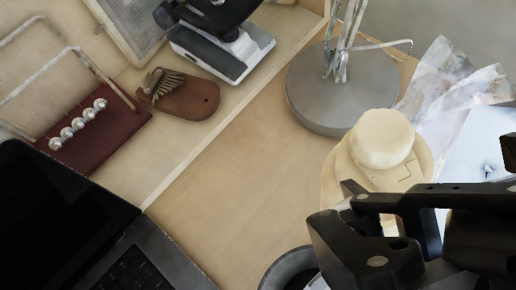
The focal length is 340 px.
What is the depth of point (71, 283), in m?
0.474
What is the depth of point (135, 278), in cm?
46.1
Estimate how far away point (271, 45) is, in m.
0.577
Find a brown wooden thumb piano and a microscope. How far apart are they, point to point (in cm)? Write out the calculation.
Brown wooden thumb piano: pixel (169, 98), depth ≈ 56.3 cm
Microscope: pixel (210, 39), depth ≈ 56.0 cm
Gap across the image ≈ 11.9 cm
Depth gap = 56.3 − 56.0 = 0.3 cm
Total distance = √(gap across the image² + depth gap²) = √(11.9² + 0.3²) = 11.9 cm
